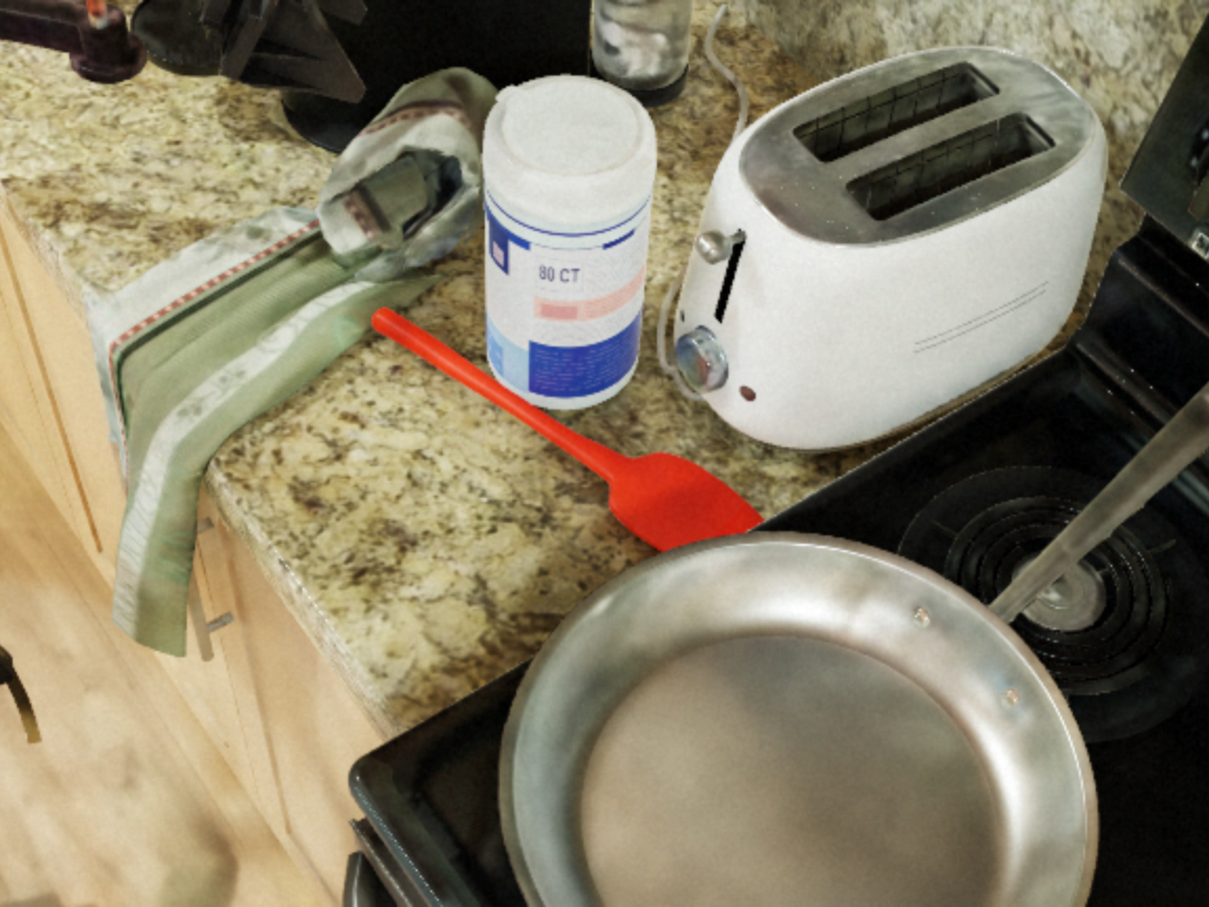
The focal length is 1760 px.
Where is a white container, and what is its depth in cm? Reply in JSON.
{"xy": [576, 145], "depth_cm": 106.7}
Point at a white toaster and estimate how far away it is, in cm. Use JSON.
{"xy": [849, 336], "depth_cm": 109.8}
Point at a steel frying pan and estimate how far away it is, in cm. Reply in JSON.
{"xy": [930, 712], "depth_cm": 100.7}
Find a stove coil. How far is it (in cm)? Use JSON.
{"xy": [1079, 597], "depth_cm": 107.1}
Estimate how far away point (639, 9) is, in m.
1.34
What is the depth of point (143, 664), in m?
2.02
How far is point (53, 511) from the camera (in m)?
2.15
